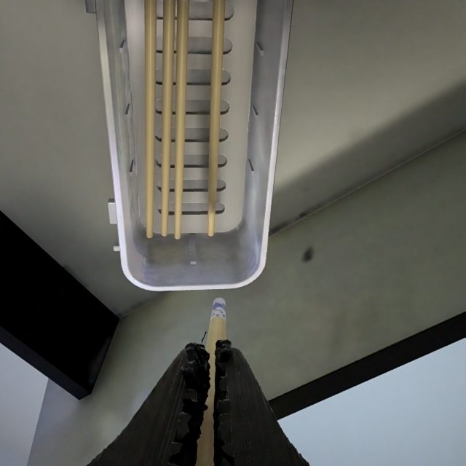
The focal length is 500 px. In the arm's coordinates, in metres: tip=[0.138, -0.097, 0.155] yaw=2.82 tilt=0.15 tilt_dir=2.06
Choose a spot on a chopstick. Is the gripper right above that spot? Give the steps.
Chopstick: pixel (166, 175)
Spot straight below the gripper: (185, 42)
Offset right in the picture ≈ -0.016 m
Offset up in the picture ≈ -0.089 m
Picture right, in the arm's axes = (cos(yaw), sin(yaw)) = (cos(2.82), sin(2.82)) = (-0.949, 0.316)
Picture up, in the arm's axes = (-sin(yaw), cos(yaw)) = (-0.316, -0.949)
Move = offset right · picture right + offset up · picture up = -0.016 · (-0.949, 0.316) + (-0.089) · (-0.316, -0.949) = (0.043, 0.079) m
New position = tip + move = (0.138, -0.097) + (0.043, 0.079) = (0.181, -0.018) m
Distance to move = √(0.043² + 0.079²) = 0.090 m
Lined up (within 0.02 m)? 0.090 ≥ 0.02, so no
